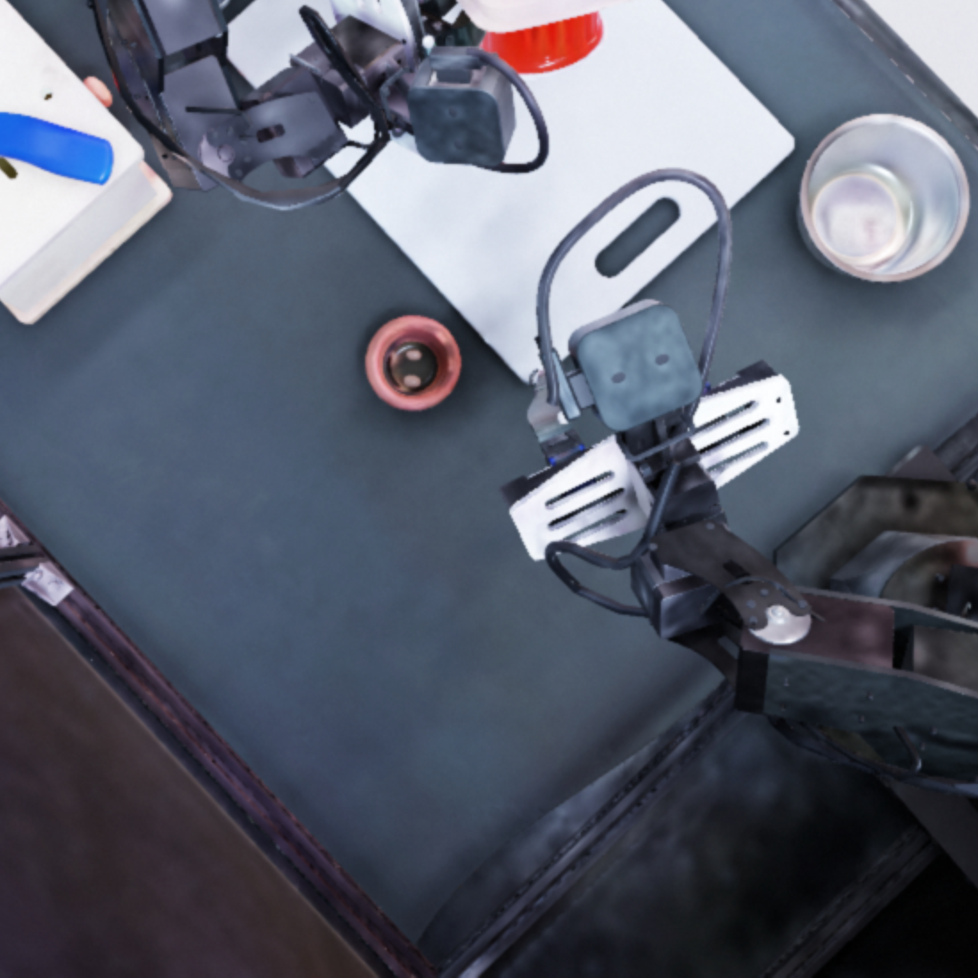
The straight-line distance between the blue utensil at (86,157) and the silver metal bowl at (898,193) is 0.596 m.
From the image, the width of the silver metal bowl at (898,193) is estimated at 0.122 m.
Between the blue utensil and the silver metal bowl at (898,193), the object deeper in the scene is the silver metal bowl.
